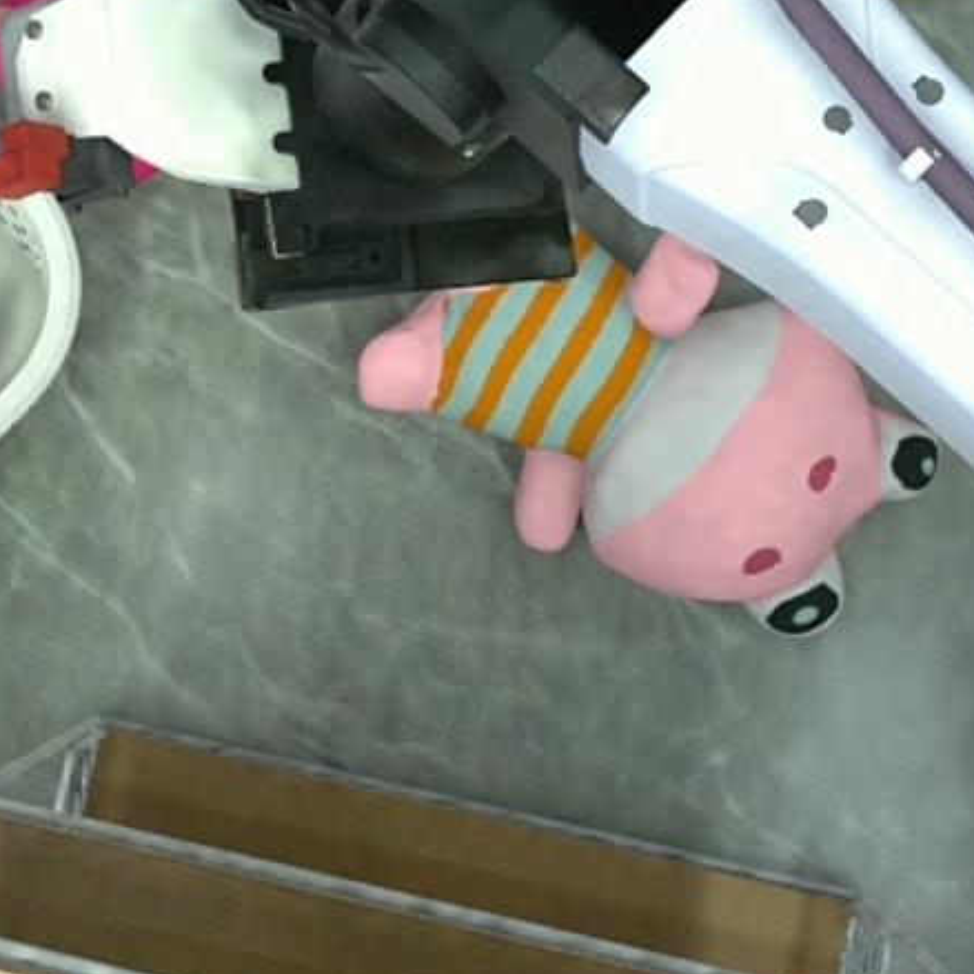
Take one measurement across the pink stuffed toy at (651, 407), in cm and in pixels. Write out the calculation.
Physical size ≈ 11.0 cm
Opposite edges: (551, 552), (720, 310)
Size in pixels = √((720 - 551)² + (552 - 310)²) = 295 px
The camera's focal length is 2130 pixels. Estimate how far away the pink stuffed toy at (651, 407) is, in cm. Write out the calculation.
Distance = focal length · physical size / size in pixels = 2130 · 11.0 / 295 = 79.4 cm
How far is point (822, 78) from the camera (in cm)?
40.6
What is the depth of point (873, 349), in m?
0.414
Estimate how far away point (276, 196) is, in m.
0.589
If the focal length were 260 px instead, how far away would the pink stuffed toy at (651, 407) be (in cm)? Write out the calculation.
Distance = focal length · physical size / size in pixels = 260 · 11.0 / 295 = 9.7 cm
